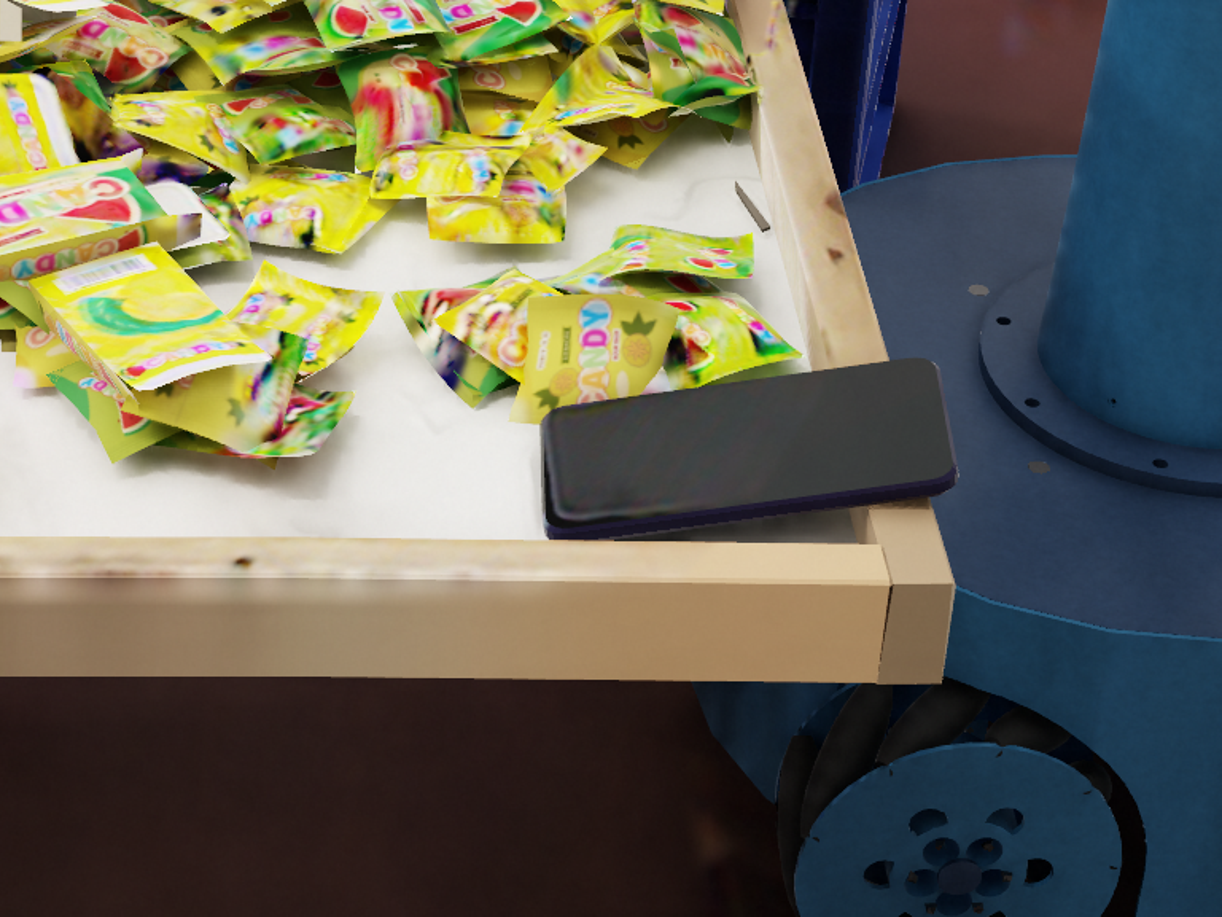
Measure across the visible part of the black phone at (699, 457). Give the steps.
Actual span ~ 15.2 cm
Opposite edges: (541, 479), (949, 423)
Span in pixels = sqrt((949 - 541)**2 + (479 - 423)**2) = 412 px
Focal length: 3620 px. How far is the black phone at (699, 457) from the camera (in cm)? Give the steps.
Distance = focal length * actual span / span in pixels = 3620 * 15.2 / 412 = 133.6 cm
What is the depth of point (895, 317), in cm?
217.9
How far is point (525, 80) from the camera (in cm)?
156.4
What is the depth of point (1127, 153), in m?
2.001
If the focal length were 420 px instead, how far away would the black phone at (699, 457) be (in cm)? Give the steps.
Distance = focal length * actual span / span in pixels = 420 * 15.2 / 412 = 15.5 cm
